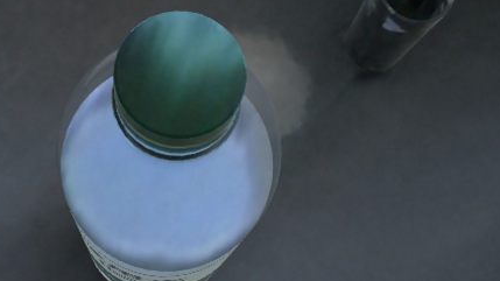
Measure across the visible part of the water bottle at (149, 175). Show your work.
Real span ≈ 6.1 cm
Edge pixels: (56, 163), (273, 193)
Span in pixels = √((273 − 56)² + (193 − 163)²) = 219 px
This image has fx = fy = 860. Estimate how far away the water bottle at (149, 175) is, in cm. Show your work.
Distance = focal length × real span / span in pixels = 860 × 6.1 / 219 = 24.0 cm
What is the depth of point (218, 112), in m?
0.195
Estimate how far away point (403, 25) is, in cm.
37.7
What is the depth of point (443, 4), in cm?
38.7
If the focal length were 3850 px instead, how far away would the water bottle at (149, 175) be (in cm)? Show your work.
Distance = focal length × real span / span in pixels = 3850 × 6.1 / 219 = 107.2 cm
